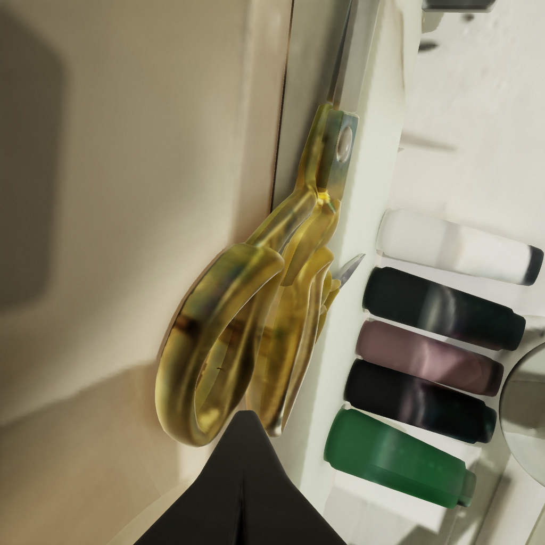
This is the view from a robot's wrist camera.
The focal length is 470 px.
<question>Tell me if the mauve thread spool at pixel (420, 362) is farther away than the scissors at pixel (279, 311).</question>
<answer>yes</answer>
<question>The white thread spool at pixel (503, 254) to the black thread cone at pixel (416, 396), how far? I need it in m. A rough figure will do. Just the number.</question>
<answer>0.14</answer>
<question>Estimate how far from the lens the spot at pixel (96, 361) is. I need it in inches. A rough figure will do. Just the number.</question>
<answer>4</answer>
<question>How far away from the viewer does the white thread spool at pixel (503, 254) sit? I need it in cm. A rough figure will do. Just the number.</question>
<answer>33</answer>
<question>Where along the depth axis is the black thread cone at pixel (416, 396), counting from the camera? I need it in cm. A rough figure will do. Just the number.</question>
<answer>39</answer>
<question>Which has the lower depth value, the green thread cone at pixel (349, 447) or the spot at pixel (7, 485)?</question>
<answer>spot at pixel (7, 485)</answer>
